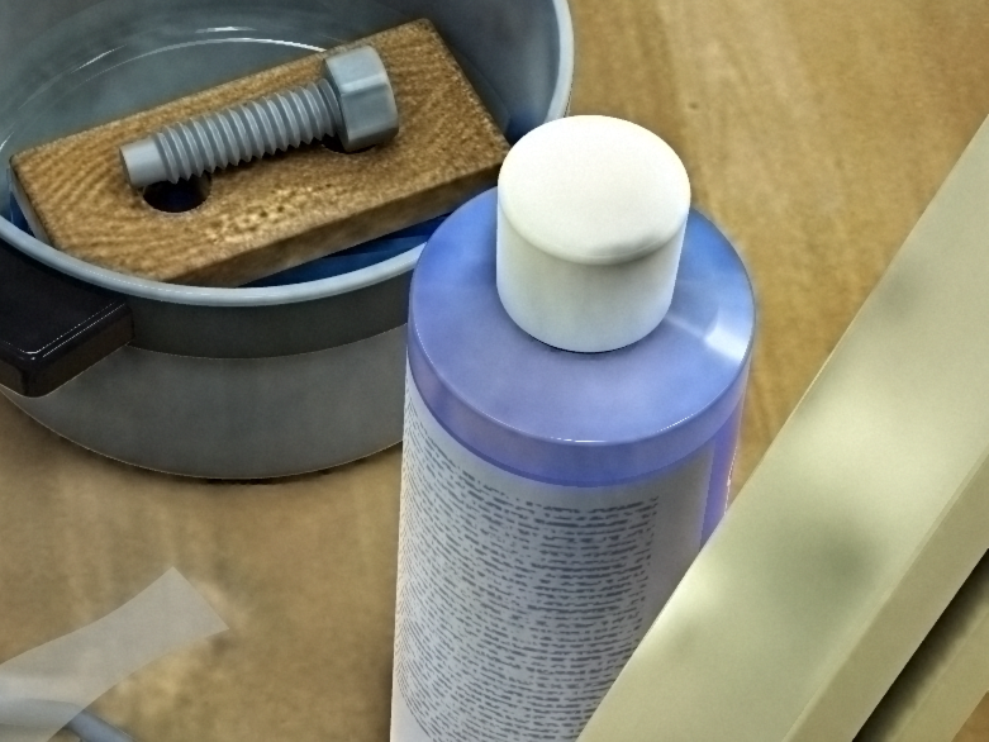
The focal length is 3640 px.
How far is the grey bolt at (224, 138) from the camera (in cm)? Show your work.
Physical span ≈ 5.3 cm
Edge pixels: (123, 169), (391, 88)
Span in pixels = √((391 − 123)² + (169 − 88)²) = 280 px
Distance = focal length × physical span / span in pixels = 3640 × 5.3 / 280 = 68.9 cm
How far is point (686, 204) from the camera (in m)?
0.512
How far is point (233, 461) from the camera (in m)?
0.671
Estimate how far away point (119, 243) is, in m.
0.681
